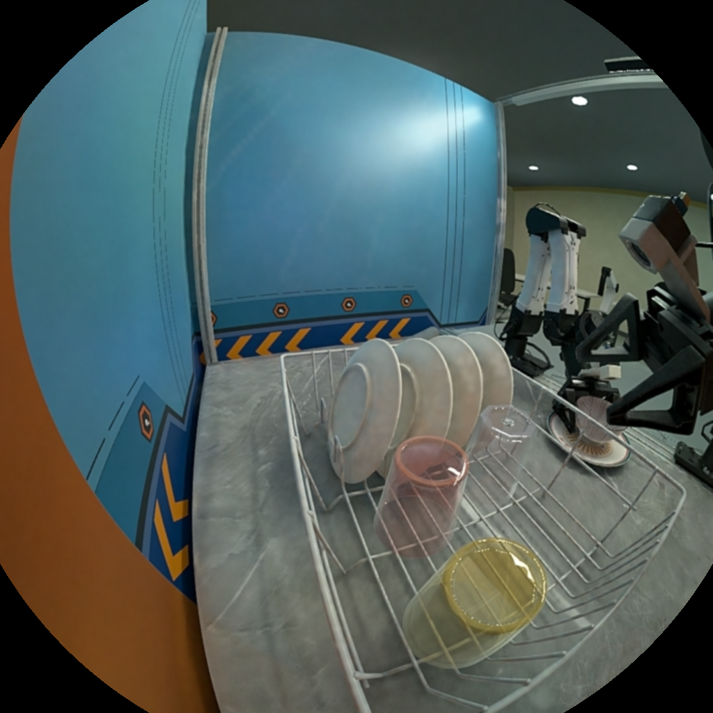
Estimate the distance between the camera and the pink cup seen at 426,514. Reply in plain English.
That's 189 mm.
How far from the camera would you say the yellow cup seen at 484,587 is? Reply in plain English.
Roughly 110 mm.
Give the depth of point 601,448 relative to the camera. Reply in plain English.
339 mm.
